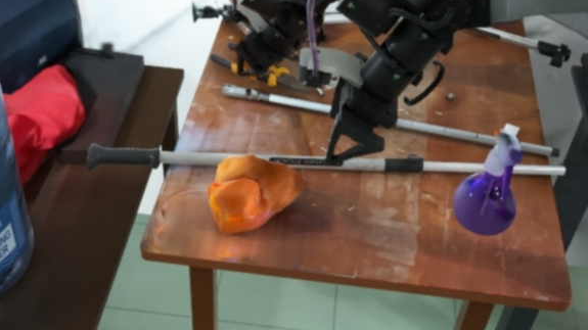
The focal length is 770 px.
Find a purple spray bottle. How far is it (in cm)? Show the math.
Location: (475, 215)
Edges: (470, 175), (499, 233)
Apparent size = sqrt((499 - 470)**2 + (233 - 175)**2) = 65 px
Real size ~ 9.4 cm
Distance from the camera = focal length * real size / apparent size = 770 * 9.4 / 65 = 111.4 cm
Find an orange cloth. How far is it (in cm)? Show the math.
Location: (242, 179)
Edges: (212, 214), (281, 163)
Apparent size = sqrt((281 - 212)**2 + (214 - 163)**2) = 86 px
Real size ~ 12.9 cm
Distance from the camera = focal length * real size / apparent size = 770 * 12.9 / 86 = 115.5 cm
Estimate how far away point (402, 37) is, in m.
0.874
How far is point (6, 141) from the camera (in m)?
1.233
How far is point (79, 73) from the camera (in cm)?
178.2
